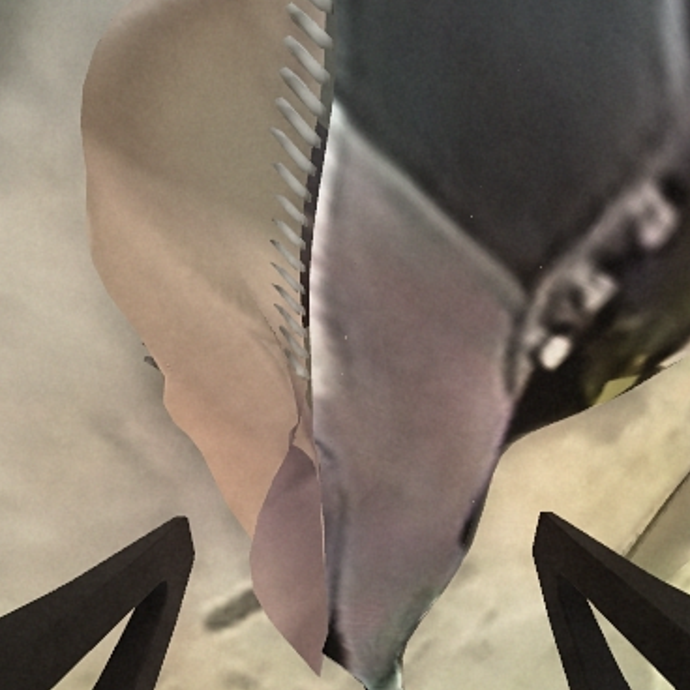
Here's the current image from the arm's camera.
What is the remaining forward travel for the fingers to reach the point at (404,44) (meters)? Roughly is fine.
0.01 m.
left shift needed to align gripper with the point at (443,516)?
Nope.
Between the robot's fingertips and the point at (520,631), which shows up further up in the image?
The robot's fingertips.
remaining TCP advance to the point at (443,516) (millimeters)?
16 mm.
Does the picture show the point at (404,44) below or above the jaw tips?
Above.
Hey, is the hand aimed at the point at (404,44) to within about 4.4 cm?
Nope.
